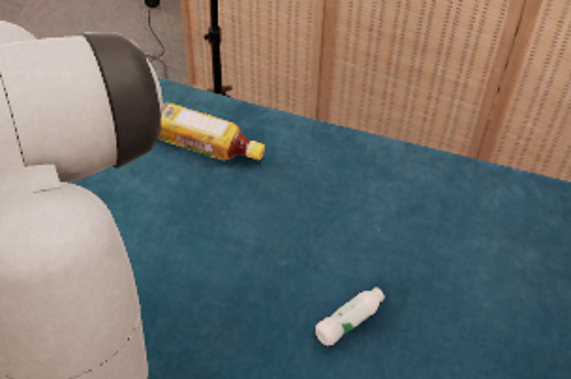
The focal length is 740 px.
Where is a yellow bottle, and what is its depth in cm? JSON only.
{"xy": [188, 126], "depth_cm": 133.9}
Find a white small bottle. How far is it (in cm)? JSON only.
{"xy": [355, 308], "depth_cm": 110.9}
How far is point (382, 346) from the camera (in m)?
1.106
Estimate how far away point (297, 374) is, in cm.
106.9
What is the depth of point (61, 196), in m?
0.483
